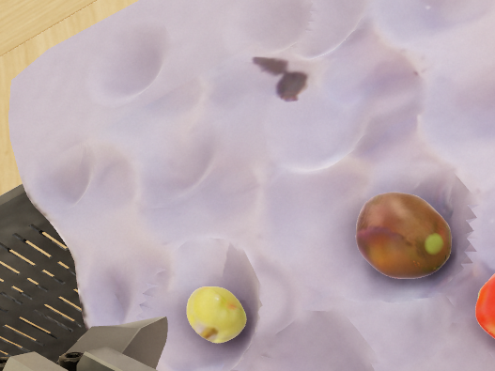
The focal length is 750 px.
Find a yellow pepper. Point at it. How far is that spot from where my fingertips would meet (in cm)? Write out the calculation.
Where the fingertips would meet: pixel (341, 321), depth ≈ 23.6 cm
Yellow pepper: pixel (217, 307), depth ≈ 38.8 cm
Ahead = object depth − fingertip depth = 38.8 − 23.6 = 15.2 cm
Right of the fingertips ≈ -6.3 cm
Down from the fingertips ≈ 0.5 cm
Straight-line distance = √(ahead² + right² + down²) = √(15.2² + (-6.3)² + 0.5²) = 16.5 cm
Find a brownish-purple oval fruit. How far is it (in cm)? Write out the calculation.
Pixel: (409, 237)
Edges: (356, 235), (451, 235)
Size in the image = 451 − 356 = 95 px
Real size ≈ 4.5 cm
Depth = focal length × real size ÷ size in the image = 750 × 4.5 ÷ 95 = 35.5 cm
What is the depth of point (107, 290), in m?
0.43
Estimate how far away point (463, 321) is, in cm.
33.1
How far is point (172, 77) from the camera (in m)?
0.46
